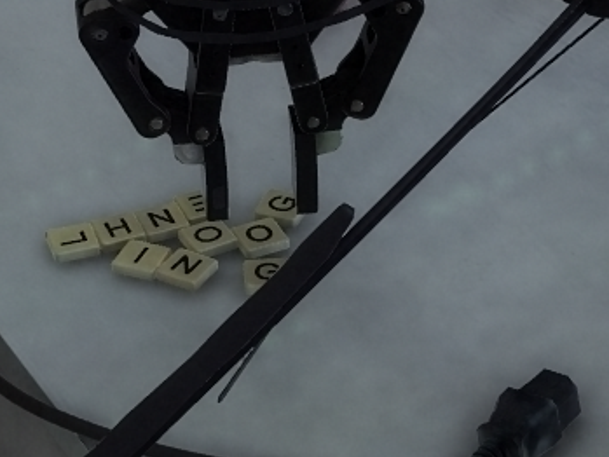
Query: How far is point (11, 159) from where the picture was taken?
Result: 1.67 metres
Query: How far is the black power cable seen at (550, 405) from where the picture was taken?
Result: 1.48 metres
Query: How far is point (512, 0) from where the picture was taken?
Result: 1.76 metres
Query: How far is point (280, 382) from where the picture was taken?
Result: 1.54 metres
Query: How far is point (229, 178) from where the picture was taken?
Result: 1.65 metres
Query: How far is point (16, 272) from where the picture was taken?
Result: 1.60 metres
